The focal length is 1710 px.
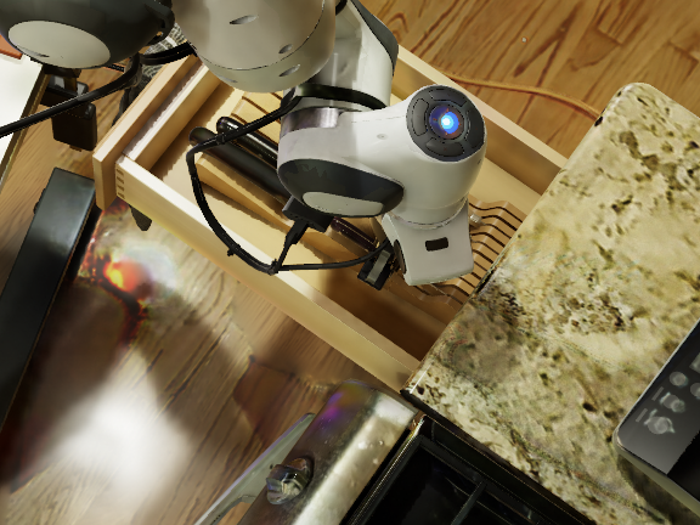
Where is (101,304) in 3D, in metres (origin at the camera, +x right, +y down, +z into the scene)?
(-0.375, 0.063, 2.583)

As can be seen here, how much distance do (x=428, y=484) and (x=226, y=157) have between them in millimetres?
411

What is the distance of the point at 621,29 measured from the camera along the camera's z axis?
9.358 ft

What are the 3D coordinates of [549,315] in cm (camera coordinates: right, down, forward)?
(19.4, 5.1, 166.1)

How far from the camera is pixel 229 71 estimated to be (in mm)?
1254

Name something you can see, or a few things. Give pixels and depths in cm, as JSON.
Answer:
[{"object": "stove", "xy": [415, 444], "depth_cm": 157.6}, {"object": "burner knob", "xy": [287, 475], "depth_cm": 156.9}]

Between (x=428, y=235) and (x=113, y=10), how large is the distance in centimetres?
51.4

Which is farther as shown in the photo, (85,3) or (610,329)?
(610,329)

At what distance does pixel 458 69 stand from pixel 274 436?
68.7 centimetres

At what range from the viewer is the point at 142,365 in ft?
8.397

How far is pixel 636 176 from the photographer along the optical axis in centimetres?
171.8

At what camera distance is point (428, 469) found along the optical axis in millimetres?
1613

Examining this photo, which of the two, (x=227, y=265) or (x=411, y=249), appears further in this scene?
(x=227, y=265)

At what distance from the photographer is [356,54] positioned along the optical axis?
1.479 m

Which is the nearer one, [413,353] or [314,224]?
[314,224]

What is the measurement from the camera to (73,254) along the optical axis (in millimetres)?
2604

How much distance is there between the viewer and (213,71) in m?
1.275

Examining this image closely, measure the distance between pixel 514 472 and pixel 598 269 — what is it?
8.65 inches
